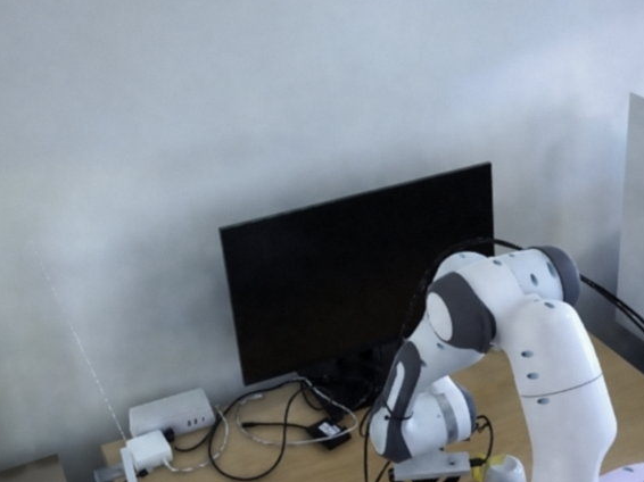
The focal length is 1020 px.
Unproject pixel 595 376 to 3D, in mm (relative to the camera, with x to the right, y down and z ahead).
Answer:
(347, 172, 1287)

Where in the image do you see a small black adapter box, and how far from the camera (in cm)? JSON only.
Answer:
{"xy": [323, 430], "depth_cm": 218.9}

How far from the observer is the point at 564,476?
1273 mm

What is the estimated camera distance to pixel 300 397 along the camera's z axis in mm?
2333

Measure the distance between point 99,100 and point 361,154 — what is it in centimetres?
60.2

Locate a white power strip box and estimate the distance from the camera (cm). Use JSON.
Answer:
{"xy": [183, 417], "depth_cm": 224.1}

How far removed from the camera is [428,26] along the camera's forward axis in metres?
2.23

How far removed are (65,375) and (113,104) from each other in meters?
0.61

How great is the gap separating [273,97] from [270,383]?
0.71m

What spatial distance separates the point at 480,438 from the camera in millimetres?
2148

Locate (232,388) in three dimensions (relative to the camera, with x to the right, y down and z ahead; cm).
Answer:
(-21.1, 34.8, 240.3)

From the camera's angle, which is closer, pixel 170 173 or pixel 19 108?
pixel 19 108

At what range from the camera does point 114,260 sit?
2.15 metres

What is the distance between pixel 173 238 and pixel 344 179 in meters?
0.41

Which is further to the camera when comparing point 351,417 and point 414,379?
point 351,417

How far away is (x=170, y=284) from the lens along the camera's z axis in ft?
7.30

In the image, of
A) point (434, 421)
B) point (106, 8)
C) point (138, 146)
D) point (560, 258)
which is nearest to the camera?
point (560, 258)

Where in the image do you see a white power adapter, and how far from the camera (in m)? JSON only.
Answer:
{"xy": [150, 446], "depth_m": 2.168}

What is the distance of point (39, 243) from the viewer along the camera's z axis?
2068mm

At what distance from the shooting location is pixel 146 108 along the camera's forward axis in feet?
6.72
